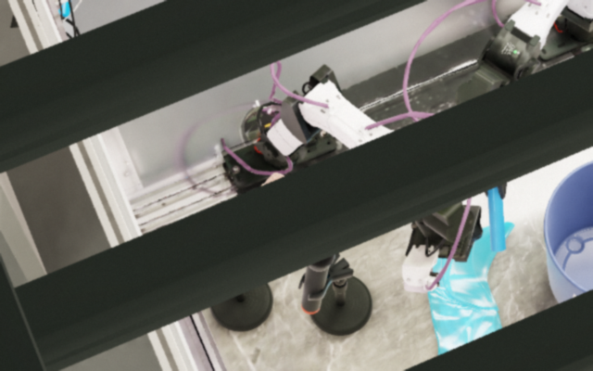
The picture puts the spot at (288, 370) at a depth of 10.8 ft.
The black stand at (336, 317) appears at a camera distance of 10.8 ft.
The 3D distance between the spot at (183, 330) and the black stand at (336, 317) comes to 0.9 ft.
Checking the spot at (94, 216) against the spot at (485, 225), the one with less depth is the spot at (485, 225).
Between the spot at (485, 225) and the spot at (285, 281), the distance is 1.2 ft.
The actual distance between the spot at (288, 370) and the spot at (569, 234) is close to 1.8 ft.
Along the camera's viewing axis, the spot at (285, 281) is 11.0 ft out.
